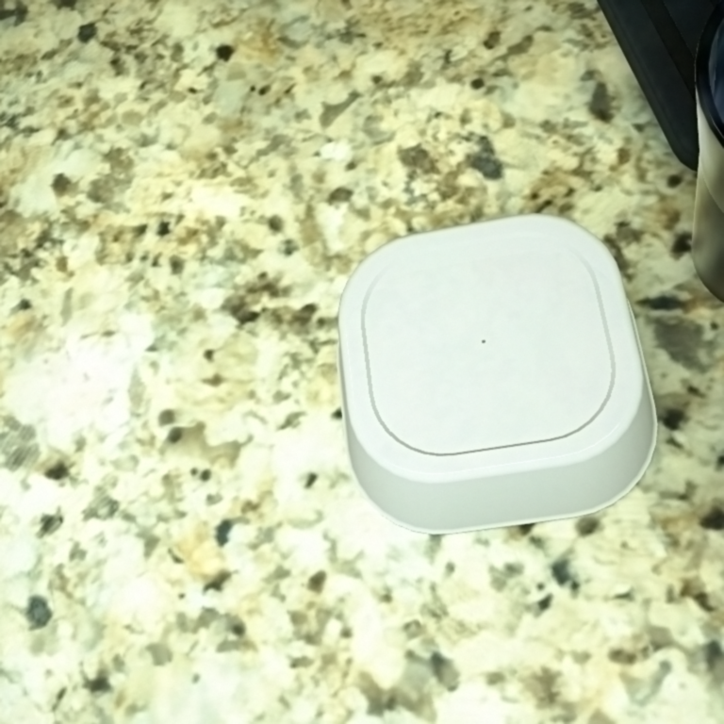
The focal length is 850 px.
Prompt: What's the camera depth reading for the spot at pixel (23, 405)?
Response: 28.2 cm

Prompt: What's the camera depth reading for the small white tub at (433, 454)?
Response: 20.9 cm

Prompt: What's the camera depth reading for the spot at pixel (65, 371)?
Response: 28.3 cm

